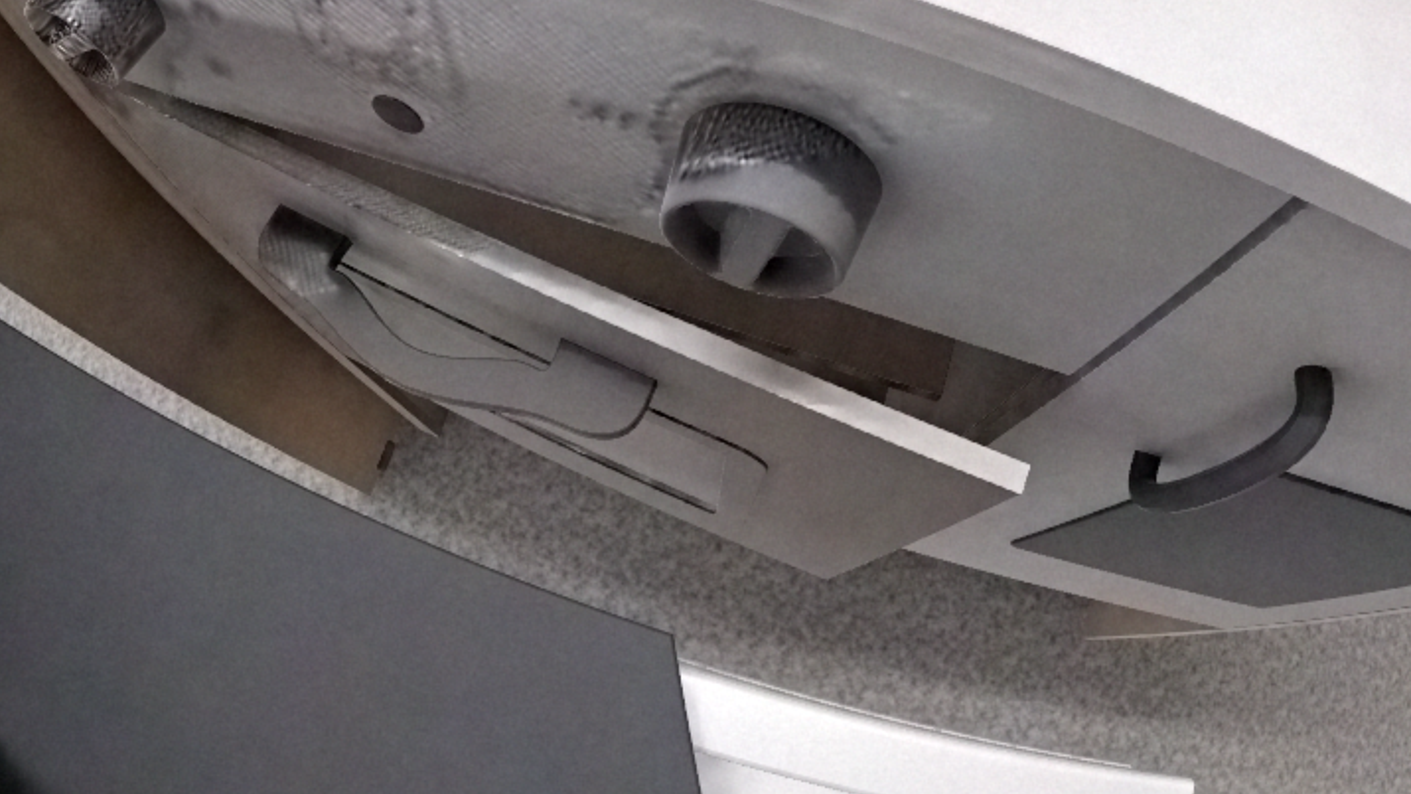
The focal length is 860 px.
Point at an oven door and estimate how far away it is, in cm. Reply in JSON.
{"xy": [504, 342], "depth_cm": 26.7}
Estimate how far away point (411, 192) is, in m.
0.370
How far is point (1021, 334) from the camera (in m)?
0.195
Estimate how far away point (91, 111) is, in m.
0.247
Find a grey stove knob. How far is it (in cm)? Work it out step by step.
Position in the image: (733, 170)
Endpoints: (673, 161), (864, 237)
Span in the image = sqrt((864 - 673)**2 + (237 - 161)**2) = 206 px
Actual span ~ 3.6 cm
Depth = focal length * actual span / span in the image = 860 * 3.6 / 206 = 15.0 cm
